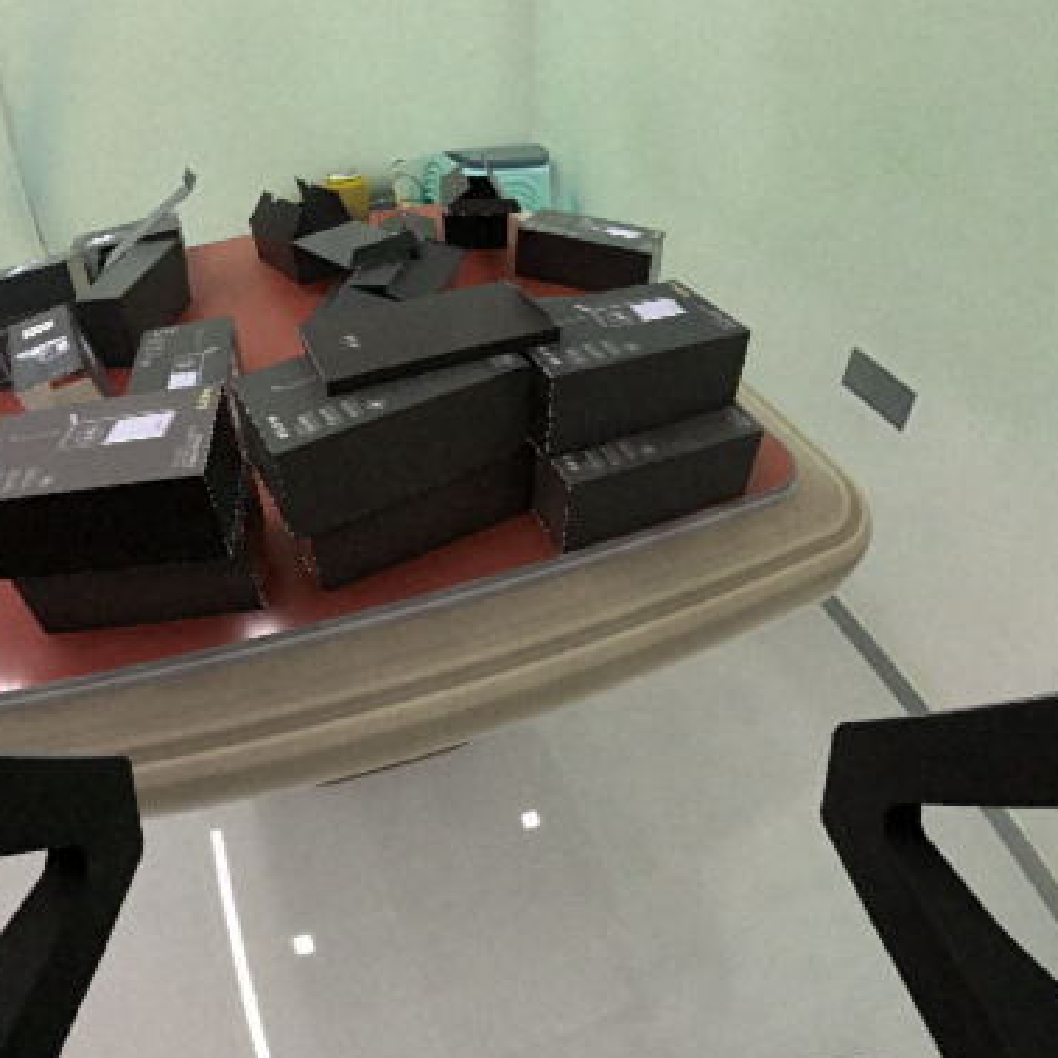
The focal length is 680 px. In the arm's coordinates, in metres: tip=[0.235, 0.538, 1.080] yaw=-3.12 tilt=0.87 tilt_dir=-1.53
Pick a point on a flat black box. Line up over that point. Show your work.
Flat black box: at (340, 368)
Going straight down, the gripper lands at: (473, 1048)
Error right in the image ≈ -0.078 m
Error up in the image ≈ 0.338 m
Image right, in the arm's axes = (cos(yaw), sin(yaw)) = (cos(-3.12), sin(-3.12)) = (-1.000, -0.022)
Image up, in the arm's axes = (-sin(yaw), cos(yaw)) = (0.022, -1.000)
Move = error right * image right + error up * image up = -0.078 * (-1.000, -0.022) + 0.338 * (0.022, -1.000) = (0.085, -0.336) m
Goal = tip + move = (0.235, 0.538) + (0.085, -0.336) = (0.320, 0.202) m
Distance to move = sqrt(0.085^2 + (-0.336)^2) = 0.347 m
Lined up already (within 0.02 m)? 0.347 >= 0.02, so no
